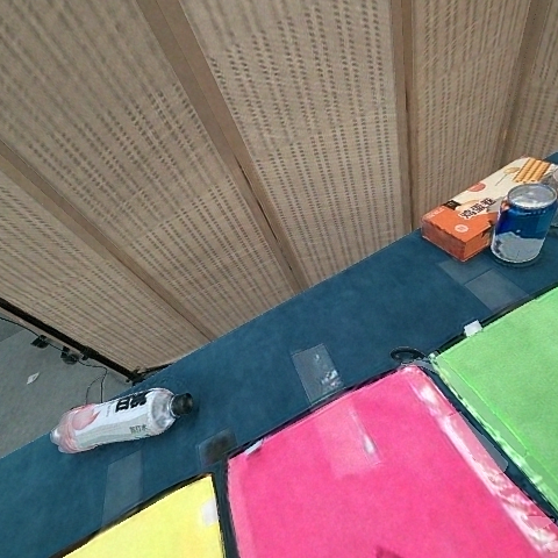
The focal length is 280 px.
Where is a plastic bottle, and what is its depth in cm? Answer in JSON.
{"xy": [98, 429], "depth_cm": 39.4}
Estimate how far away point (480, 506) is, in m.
0.269
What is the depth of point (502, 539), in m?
0.251
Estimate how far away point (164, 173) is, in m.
0.700
